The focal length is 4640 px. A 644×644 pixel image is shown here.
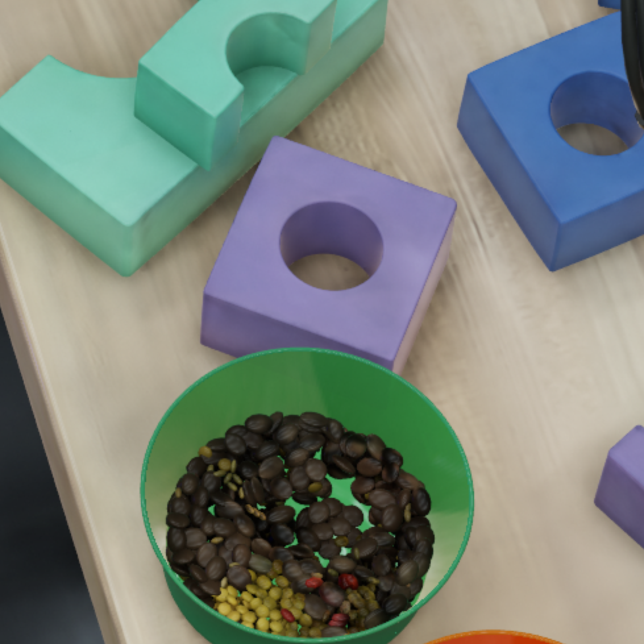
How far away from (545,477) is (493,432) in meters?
0.027

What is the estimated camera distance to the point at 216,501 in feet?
5.587

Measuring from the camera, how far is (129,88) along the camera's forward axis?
5.810 feet

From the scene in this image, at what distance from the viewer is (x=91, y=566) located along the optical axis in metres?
1.725

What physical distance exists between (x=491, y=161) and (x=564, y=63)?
0.047 m

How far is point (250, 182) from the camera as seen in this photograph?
1.754 metres

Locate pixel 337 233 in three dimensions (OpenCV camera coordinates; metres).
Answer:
(0.006, -0.034, 1.772)

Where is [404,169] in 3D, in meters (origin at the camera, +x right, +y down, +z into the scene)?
(0.032, -0.060, 1.808)

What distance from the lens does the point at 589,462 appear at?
1.749 meters

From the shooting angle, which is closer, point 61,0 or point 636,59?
point 636,59

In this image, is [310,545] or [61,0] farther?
[61,0]

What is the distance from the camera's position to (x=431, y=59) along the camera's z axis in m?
1.836

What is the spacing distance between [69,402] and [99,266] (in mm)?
61

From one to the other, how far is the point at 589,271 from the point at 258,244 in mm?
137

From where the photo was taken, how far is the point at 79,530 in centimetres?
173.3

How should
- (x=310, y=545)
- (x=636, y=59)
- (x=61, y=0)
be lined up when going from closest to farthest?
(x=636, y=59), (x=310, y=545), (x=61, y=0)

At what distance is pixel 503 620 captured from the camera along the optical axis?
1.712 metres
